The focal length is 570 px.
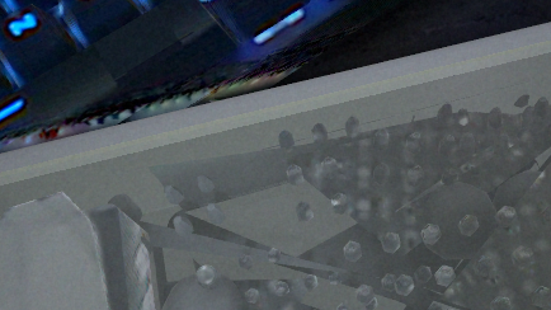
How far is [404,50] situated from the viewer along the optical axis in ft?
0.548

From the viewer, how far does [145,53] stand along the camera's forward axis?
141mm

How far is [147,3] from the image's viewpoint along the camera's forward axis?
15.3 cm

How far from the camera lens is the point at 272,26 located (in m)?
0.151

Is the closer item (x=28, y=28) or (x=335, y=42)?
(x=28, y=28)

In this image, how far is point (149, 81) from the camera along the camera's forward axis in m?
0.143

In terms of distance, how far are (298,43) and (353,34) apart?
2.2 centimetres

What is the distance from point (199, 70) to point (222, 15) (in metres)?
0.016

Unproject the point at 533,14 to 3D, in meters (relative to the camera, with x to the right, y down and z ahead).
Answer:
(0.078, -0.042, 0.167)

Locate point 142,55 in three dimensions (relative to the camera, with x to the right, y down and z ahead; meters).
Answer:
(-0.032, -0.024, 0.141)

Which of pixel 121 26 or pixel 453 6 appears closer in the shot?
pixel 121 26

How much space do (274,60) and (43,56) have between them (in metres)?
0.058

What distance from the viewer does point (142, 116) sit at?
150 mm

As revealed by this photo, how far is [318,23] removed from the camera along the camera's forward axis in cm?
15.6

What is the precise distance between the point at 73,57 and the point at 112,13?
0.015m

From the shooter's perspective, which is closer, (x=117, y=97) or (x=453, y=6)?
(x=117, y=97)

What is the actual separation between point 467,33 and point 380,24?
2.6 cm

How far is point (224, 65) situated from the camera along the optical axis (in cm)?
15.4

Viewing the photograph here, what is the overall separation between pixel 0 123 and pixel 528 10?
148 mm

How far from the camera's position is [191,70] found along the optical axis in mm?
147

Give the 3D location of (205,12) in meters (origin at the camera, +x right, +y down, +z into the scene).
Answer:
(-0.017, -0.035, 0.144)
